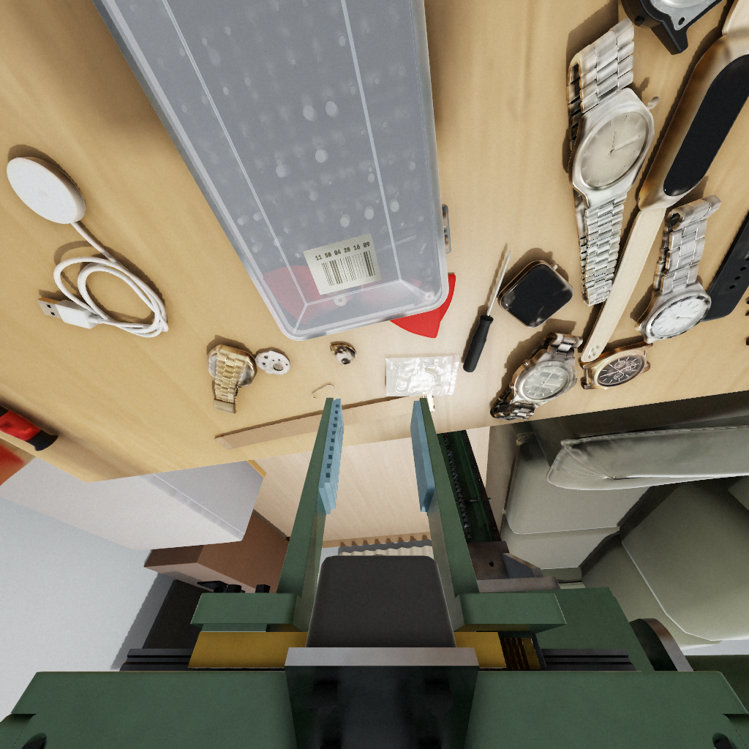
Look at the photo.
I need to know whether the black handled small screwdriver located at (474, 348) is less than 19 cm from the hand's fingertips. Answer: yes
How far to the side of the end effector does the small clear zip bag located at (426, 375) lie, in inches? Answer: right 1.7 in
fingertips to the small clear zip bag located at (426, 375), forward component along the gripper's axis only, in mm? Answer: 74 mm
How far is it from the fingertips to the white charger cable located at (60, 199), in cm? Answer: 20.2 cm
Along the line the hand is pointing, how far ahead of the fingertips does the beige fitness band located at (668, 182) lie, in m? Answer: 0.068 m
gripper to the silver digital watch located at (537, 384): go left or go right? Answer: right
